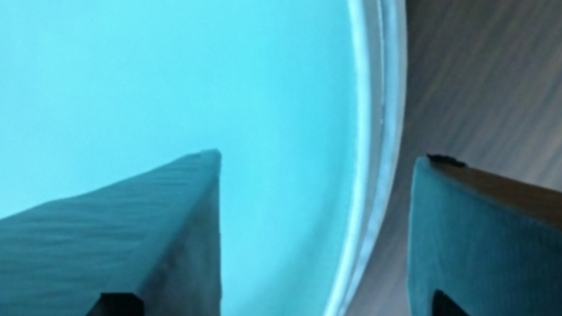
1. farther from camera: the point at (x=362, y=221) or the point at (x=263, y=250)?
The point at (x=263, y=250).
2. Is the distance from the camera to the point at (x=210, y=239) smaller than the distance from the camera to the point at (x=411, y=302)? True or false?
True.
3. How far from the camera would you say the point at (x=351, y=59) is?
0.14 m.
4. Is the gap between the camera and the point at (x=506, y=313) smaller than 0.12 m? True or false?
True.
